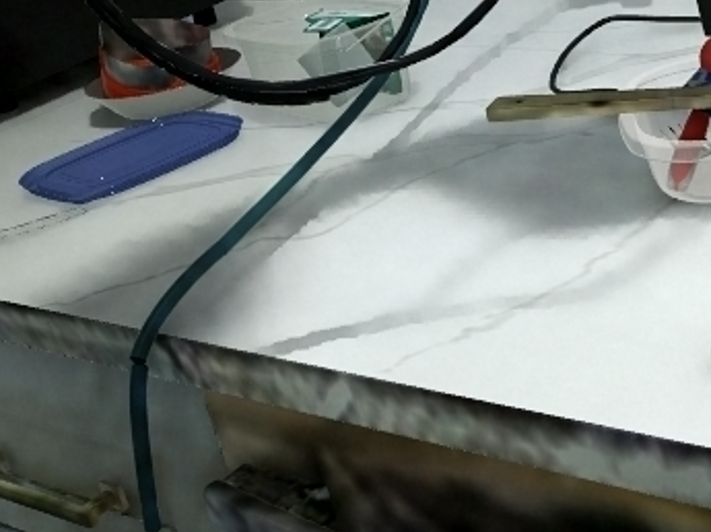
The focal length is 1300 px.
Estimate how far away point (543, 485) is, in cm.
61.0
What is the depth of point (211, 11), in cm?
137.0
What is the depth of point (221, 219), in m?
0.839
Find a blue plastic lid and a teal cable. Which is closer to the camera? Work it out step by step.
Blue plastic lid: pixel (153, 157), depth ~ 96.2 cm
Teal cable: pixel (147, 506), depth ~ 67.9 cm
Comparison: 67.9 < 96.2
Closer: teal cable
